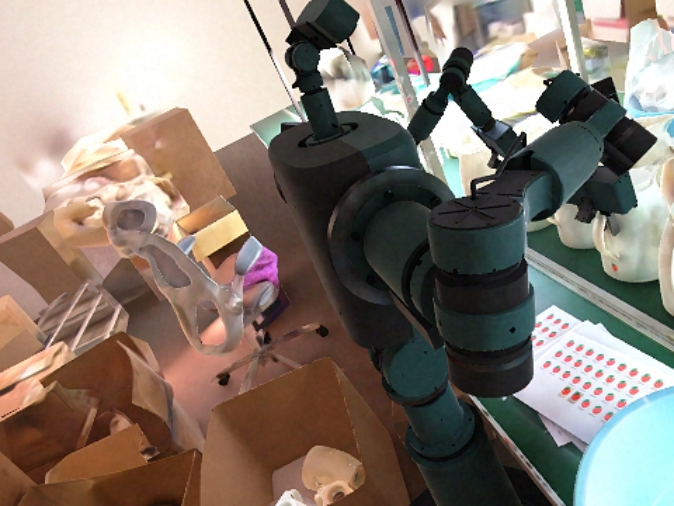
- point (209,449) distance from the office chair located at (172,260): 0.78m
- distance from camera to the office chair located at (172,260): 2.09m
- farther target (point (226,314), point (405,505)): point (226,314)
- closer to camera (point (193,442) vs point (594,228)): point (594,228)
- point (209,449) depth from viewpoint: 1.67m
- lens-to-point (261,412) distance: 1.88m
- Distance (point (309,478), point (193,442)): 0.58m
